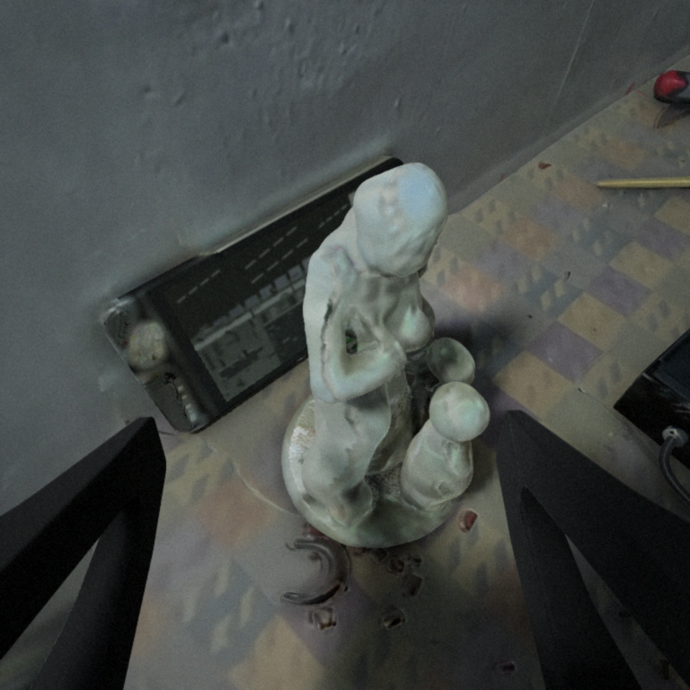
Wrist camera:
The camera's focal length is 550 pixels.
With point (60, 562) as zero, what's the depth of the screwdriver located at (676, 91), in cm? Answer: 31.6 centimetres, approximately.
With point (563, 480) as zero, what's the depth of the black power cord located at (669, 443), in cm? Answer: 15.1 centimetres, approximately.
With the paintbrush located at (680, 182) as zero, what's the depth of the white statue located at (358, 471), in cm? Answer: -14.7 centimetres, approximately.
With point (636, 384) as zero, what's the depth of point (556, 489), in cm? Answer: -15.4 centimetres, approximately.
